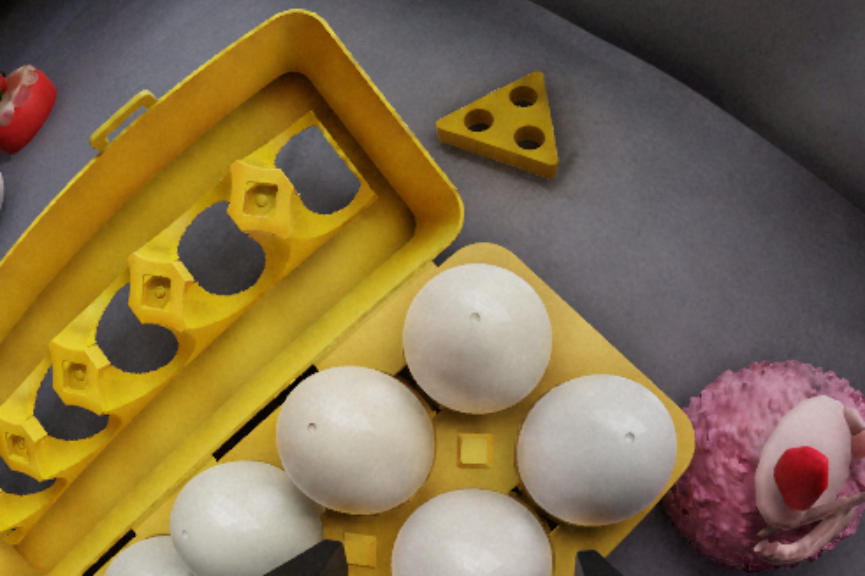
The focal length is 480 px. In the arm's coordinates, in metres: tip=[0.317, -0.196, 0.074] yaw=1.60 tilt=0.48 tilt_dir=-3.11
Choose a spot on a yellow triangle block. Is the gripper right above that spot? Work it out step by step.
Yellow triangle block: at (494, 106)
Where the gripper would land: (473, 533)
Offset right in the image ≈ 0.006 m
Offset up in the image ≈ 0.158 m
Image right, in the arm's axes = (cos(yaw), sin(yaw)) = (cos(1.60), sin(1.60)) = (-0.029, 1.000)
Image up, in the arm's axes = (-sin(yaw), cos(yaw)) = (-1.000, -0.029)
Move = offset right × image right + offset up × image up = 0.006 × (-0.029, 1.000) + 0.158 × (-1.000, -0.029) = (-0.158, 0.001) m
Goal = tip + move = (0.317, -0.196) + (-0.158, 0.001) = (0.159, -0.195) m
Distance to move = √((-0.158)² + 0.001²) = 0.158 m
Lined up (within 0.02 m)? 0.158 ≥ 0.02, so no
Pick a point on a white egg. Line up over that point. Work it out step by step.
White egg: at (621, 438)
Where the gripper would land: (473, 533)
Offset right in the image ≈ 0.034 m
Offset up in the image ≈ 0.029 m
Image right, in the arm's axes = (cos(yaw), sin(yaw)) = (cos(1.60), sin(1.60)) = (-0.029, 1.000)
Image up, in the arm's axes = (-sin(yaw), cos(yaw)) = (-1.000, -0.029)
Move = offset right × image right + offset up × image up = 0.034 × (-0.029, 1.000) + 0.029 × (-1.000, -0.029) = (-0.030, 0.033) m
Goal = tip + move = (0.317, -0.196) + (-0.030, 0.033) = (0.287, -0.163) m
Distance to move = √((-0.030)² + 0.033²) = 0.045 m
Already lined up (within 0.02 m)? 0.045 ≥ 0.02, so no
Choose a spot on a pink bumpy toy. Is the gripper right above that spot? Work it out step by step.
Pink bumpy toy: at (762, 468)
Where the gripper would land: (473, 533)
Offset right in the image ≈ 0.074 m
Offset up in the image ≈ 0.018 m
Image right, in the arm's axes = (cos(yaw), sin(yaw)) = (cos(1.60), sin(1.60)) = (-0.029, 1.000)
Image up, in the arm's axes = (-sin(yaw), cos(yaw)) = (-1.000, -0.029)
Move = offset right × image right + offset up × image up = 0.074 × (-0.029, 1.000) + 0.018 × (-1.000, -0.029) = (-0.020, 0.073) m
Goal = tip + move = (0.317, -0.196) + (-0.020, 0.073) = (0.297, -0.123) m
Distance to move = √((-0.020)² + 0.073²) = 0.076 m
Lined up (within 0.02 m)? 0.076 ≥ 0.02, so no
